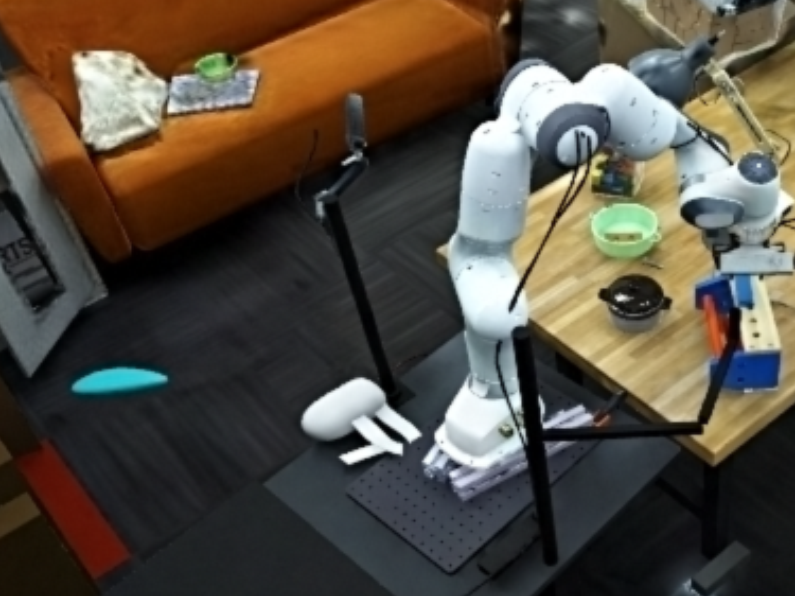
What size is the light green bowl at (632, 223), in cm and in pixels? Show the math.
Actual size ≈ 14.8 cm
Edges: (596, 237), (656, 222)
Apparent size = √((656 - 596)² + (237 - 222)²) = 62 px
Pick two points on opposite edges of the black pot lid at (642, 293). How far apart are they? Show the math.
Actual size ≈ 12.2 cm
Edges: (606, 293), (663, 293)
Apparent size = 663 - 606 = 57 px
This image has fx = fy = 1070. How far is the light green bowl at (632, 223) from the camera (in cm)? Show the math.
Depth = focal length · actual size / apparent size = 1070 · 14.8 / 62 = 255.4 cm
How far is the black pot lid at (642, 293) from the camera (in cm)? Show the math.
Depth = focal length · actual size / apparent size = 1070 · 12.2 / 57 = 229.0 cm
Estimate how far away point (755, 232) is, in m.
1.969
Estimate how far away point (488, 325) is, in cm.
177.7
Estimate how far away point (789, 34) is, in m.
3.150
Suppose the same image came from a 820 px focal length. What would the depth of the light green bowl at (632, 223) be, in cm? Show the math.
Depth = focal length · actual size / apparent size = 820 · 14.8 / 62 = 195.7 cm
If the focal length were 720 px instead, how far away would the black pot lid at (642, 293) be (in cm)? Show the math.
Depth = focal length · actual size / apparent size = 720 · 12.2 / 57 = 154.1 cm
